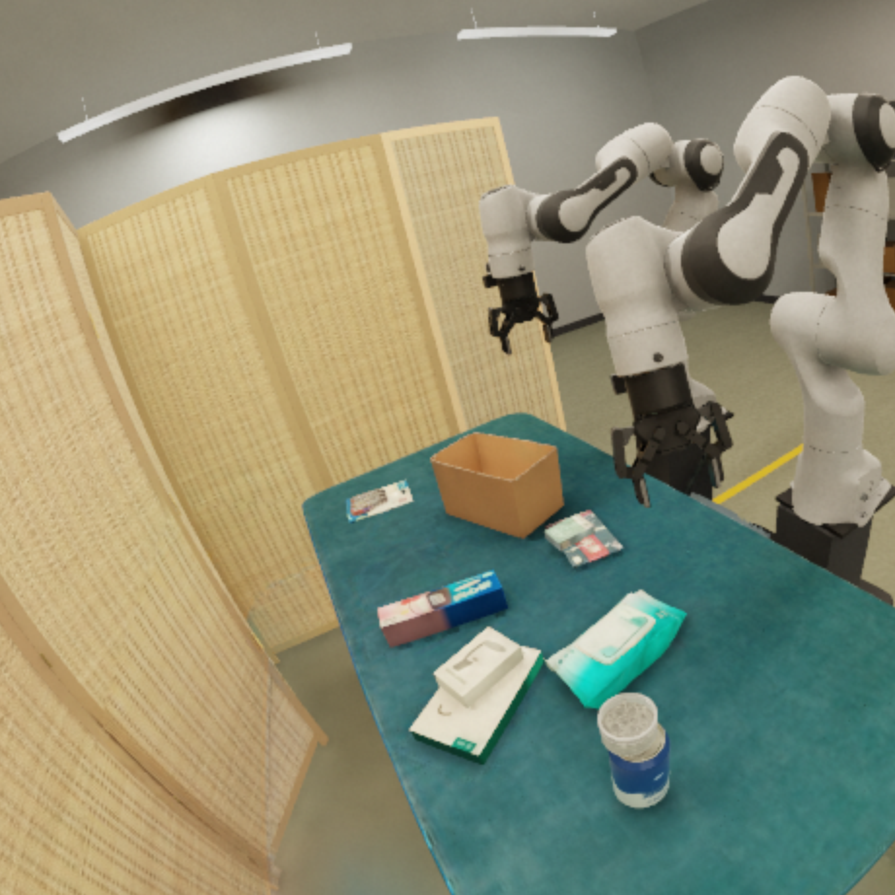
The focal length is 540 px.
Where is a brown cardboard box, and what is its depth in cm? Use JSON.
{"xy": [522, 481], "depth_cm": 96.9}
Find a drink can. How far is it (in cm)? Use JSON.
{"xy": [643, 775], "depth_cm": 44.5}
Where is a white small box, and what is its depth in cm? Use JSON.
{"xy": [467, 664], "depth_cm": 69.0}
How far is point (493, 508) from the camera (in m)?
1.038
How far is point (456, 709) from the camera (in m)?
0.654
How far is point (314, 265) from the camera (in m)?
1.572
